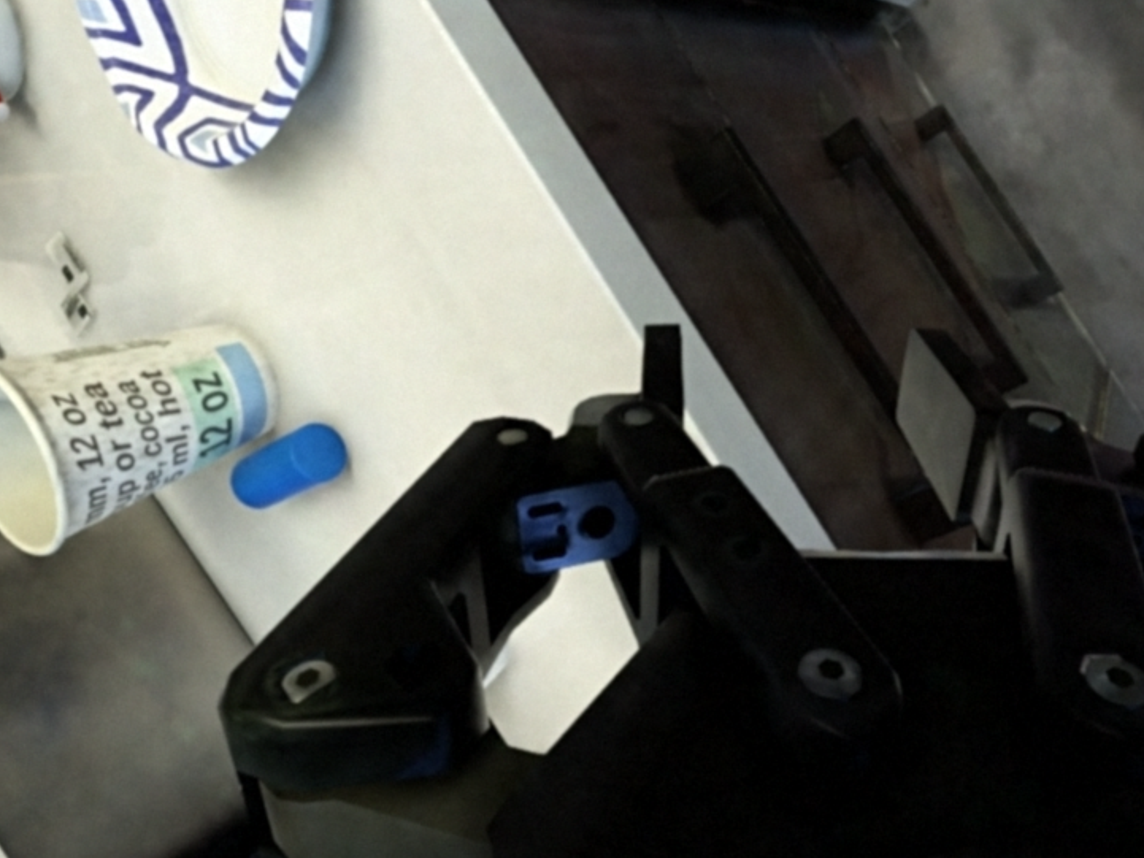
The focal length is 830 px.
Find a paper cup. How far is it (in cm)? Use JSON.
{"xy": [92, 448], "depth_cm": 34.3}
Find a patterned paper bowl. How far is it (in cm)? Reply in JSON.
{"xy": [238, 7], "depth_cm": 36.0}
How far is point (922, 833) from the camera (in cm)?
6.7
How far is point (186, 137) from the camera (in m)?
0.345
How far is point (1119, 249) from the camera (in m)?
0.980
